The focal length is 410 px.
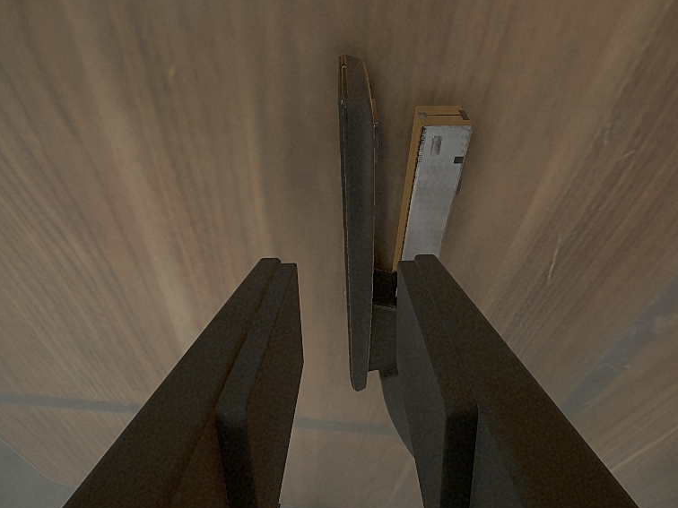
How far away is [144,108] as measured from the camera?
0.155 m

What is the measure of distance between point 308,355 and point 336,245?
97mm

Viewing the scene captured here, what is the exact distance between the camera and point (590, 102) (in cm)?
14.2

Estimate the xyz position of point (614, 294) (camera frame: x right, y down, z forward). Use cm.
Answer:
(13.9, 2.0, 20.6)

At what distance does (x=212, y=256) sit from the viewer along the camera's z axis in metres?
0.206

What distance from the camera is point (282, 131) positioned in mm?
157

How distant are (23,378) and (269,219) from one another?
26.1cm

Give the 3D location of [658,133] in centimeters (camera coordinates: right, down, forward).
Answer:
(11.6, -4.4, 14.8)

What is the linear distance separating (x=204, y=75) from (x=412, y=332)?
0.128 metres

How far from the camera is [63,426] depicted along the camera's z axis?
363mm

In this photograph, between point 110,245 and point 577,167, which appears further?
point 110,245

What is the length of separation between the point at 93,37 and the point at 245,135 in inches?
2.27

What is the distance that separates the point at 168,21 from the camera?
13.4cm

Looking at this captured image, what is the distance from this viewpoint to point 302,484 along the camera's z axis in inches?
16.82

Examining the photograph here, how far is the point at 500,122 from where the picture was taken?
0.489 feet

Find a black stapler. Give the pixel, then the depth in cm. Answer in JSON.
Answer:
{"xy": [430, 176], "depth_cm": 13.6}

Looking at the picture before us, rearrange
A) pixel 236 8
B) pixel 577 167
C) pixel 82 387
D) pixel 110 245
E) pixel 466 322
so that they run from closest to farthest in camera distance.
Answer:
pixel 466 322 < pixel 236 8 < pixel 577 167 < pixel 110 245 < pixel 82 387

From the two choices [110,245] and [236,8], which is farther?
[110,245]
